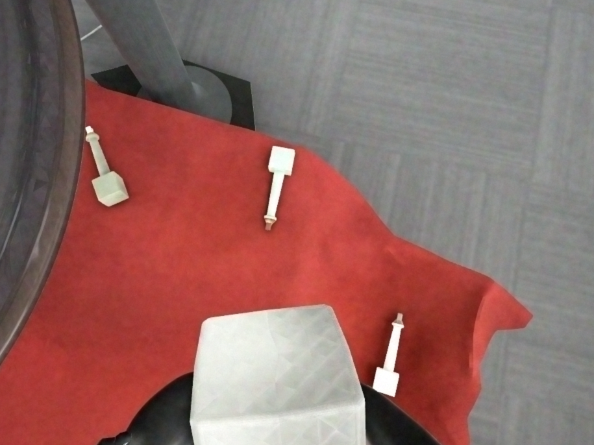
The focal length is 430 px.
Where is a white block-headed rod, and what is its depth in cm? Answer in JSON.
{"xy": [390, 380], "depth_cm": 80.3}
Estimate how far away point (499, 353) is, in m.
0.959
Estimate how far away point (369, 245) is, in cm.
83.0
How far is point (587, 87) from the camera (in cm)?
108.8
